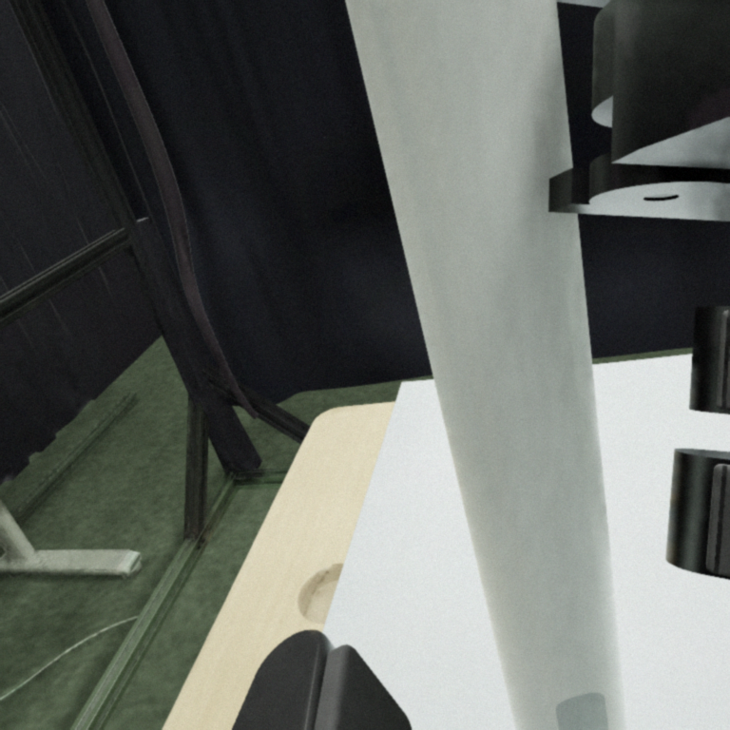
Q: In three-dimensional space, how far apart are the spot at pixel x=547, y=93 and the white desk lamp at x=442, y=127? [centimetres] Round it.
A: 1 centimetre.
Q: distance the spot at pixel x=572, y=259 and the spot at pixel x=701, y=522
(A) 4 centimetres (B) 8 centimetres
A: B
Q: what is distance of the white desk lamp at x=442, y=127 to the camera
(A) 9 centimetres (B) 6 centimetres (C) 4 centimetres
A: B
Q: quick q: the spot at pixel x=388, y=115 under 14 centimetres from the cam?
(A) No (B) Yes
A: B
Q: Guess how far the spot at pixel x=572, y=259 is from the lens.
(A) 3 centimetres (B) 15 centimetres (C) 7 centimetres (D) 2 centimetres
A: C
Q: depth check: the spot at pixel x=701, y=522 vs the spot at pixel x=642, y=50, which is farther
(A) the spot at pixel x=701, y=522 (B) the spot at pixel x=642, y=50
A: A
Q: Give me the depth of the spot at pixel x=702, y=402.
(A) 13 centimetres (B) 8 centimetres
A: A
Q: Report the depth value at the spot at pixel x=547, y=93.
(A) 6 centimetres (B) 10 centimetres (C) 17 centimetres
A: A
